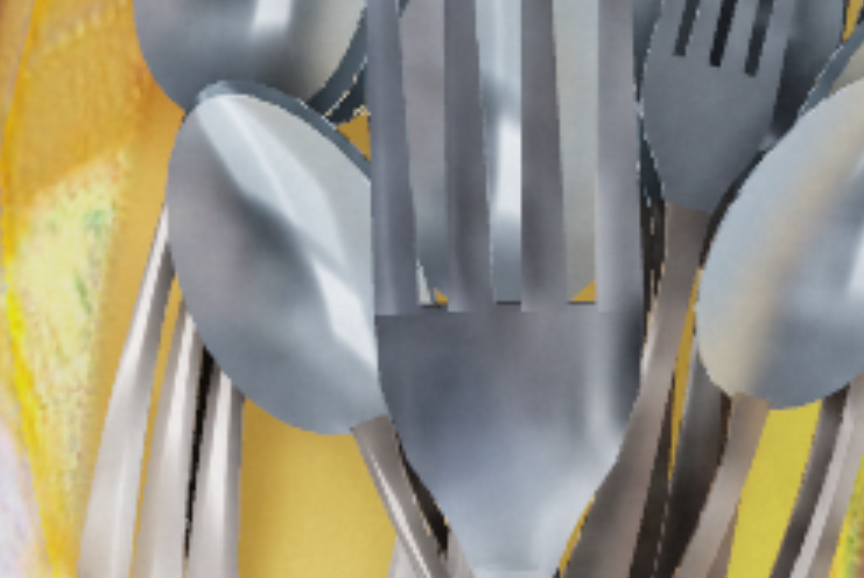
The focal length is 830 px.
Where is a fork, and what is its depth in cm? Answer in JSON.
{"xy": [554, 401], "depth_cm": 8.1}
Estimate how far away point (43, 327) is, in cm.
15.2
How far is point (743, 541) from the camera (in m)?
0.174
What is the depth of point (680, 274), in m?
0.145
